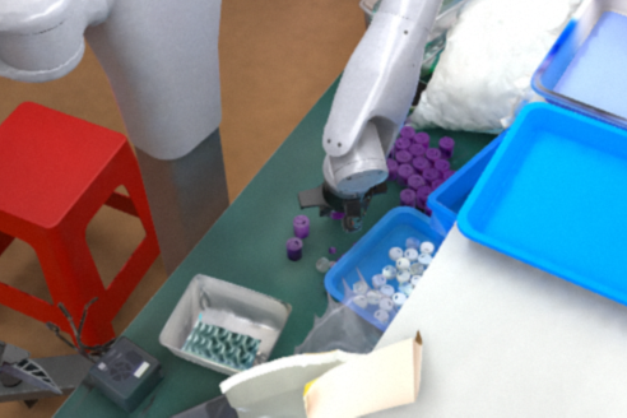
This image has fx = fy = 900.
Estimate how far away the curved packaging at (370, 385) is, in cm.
84.9
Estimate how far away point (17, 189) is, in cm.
194.5
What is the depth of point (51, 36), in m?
1.082
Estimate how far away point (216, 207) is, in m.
1.634
